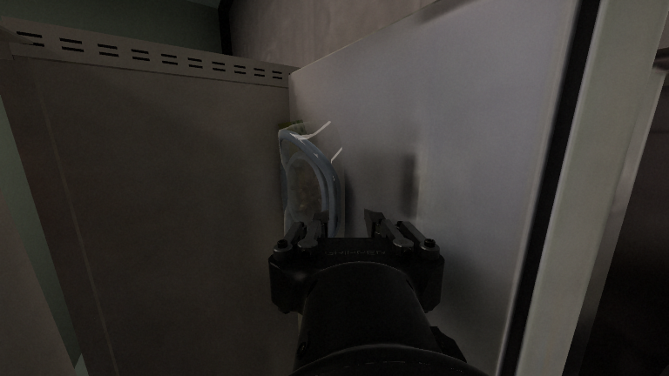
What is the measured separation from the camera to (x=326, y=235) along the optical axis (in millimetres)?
177

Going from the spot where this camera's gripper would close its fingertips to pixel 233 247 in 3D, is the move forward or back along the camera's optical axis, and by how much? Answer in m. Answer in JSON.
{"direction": "forward", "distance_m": 0.106}

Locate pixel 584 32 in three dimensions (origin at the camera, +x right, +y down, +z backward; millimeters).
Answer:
(118, -74, -108)

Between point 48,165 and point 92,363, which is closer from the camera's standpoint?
point 48,165

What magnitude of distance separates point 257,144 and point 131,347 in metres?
0.31

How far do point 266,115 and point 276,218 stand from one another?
16.3cm

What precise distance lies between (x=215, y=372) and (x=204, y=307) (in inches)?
4.84

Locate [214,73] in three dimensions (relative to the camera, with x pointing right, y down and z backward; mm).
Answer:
(-150, -144, -286)

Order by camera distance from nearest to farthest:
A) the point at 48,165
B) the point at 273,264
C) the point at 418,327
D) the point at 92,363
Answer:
the point at 418,327 < the point at 273,264 < the point at 48,165 < the point at 92,363

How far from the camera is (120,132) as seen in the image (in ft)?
0.82

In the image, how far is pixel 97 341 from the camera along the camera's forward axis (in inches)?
10.67

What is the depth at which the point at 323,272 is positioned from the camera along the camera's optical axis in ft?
0.31

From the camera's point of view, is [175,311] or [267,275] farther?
[267,275]

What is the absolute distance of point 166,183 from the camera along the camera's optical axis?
11.11 inches

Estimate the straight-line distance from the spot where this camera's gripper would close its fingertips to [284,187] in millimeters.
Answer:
142

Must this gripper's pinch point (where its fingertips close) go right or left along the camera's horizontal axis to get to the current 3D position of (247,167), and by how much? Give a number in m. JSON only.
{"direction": "left", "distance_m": 0.139}

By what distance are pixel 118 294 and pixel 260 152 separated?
245 millimetres

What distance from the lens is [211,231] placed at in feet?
1.05

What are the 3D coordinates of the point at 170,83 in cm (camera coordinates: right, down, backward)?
(-19.3, -12.2, -26.7)

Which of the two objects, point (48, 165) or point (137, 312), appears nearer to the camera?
point (48, 165)

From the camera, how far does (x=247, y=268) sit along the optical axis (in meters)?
0.36

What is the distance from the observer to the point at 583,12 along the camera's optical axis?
0.11 metres

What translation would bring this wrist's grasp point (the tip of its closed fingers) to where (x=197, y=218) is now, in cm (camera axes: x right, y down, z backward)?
(-19.8, 1.7, -7.2)

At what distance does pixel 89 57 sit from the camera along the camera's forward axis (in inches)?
8.86

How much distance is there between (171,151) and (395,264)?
0.30 meters

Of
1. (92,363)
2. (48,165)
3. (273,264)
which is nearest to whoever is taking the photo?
(273,264)

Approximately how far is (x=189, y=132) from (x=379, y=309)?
31.2 centimetres
